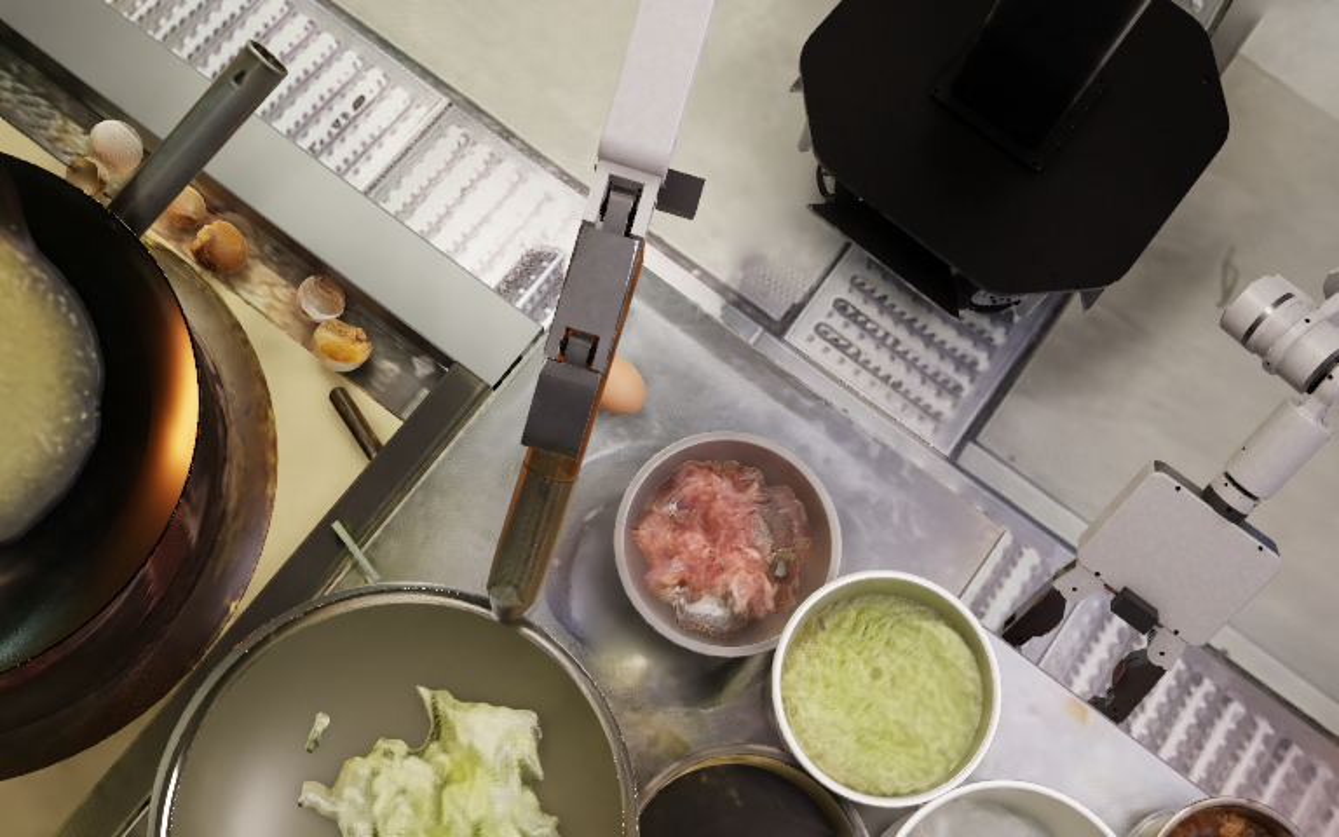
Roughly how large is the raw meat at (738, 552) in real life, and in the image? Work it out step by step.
True size ≈ 13.3 cm
Edge pixels: (633, 525), (800, 568)
Size in pixels = √((800 − 633)² + (568 − 525)²) = 172 px
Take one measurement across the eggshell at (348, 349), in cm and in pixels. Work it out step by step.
True size ≈ 4.5 cm
Edge pixels: (314, 337), (367, 356)
Size in pixels = √((367 − 314)² + (356 − 337)²) = 56 px
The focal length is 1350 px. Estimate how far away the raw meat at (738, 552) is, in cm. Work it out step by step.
Distance from the camera = focal length × true size / size in pixels = 1350 × 13.3 / 172 = 104.4 cm
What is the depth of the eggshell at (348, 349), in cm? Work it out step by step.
Distance from the camera = focal length × true size / size in pixels = 1350 × 4.5 / 56 = 108.5 cm
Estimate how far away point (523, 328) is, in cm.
108.0
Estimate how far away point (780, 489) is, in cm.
104.6
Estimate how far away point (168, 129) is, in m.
1.103
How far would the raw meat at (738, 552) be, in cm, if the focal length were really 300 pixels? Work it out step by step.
Distance from the camera = focal length × true size / size in pixels = 300 × 13.3 / 172 = 23.2 cm
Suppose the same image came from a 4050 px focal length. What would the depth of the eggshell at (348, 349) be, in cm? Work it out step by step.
Distance from the camera = focal length × true size / size in pixels = 4050 × 4.5 / 56 = 325.4 cm
